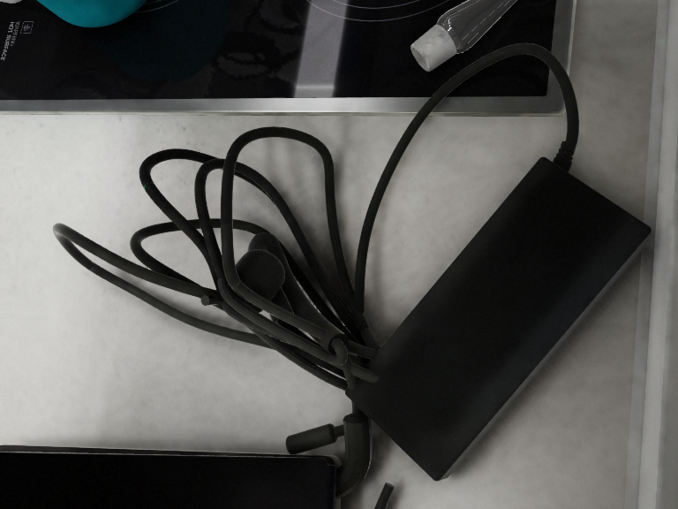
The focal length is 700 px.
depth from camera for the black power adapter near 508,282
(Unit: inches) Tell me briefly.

Maybe 14.4 in.

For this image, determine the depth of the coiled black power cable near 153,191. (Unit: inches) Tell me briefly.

14.6 in or so.

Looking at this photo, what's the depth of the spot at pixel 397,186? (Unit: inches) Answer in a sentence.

Its depth is about 16.9 in.

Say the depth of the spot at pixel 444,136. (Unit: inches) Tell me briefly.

Looks like 16.8 in.

